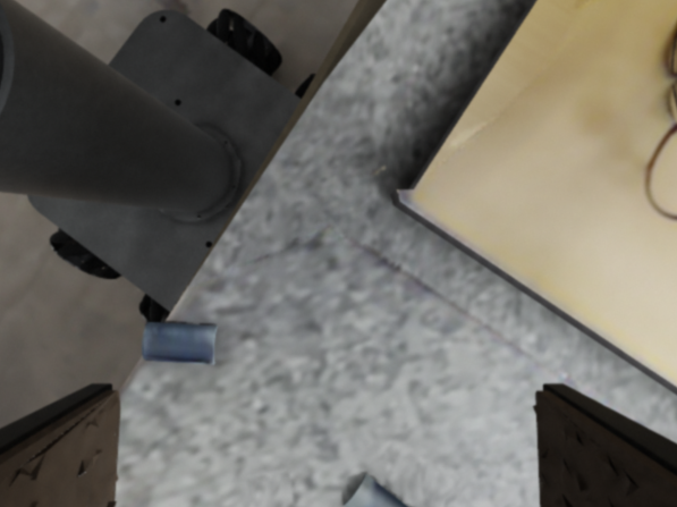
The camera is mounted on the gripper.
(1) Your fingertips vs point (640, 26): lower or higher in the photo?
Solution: lower
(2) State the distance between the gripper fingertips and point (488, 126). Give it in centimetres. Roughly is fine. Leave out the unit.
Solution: 10
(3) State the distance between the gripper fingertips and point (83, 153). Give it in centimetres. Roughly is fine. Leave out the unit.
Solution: 39
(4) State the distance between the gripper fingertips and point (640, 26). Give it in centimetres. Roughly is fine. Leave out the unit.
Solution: 14
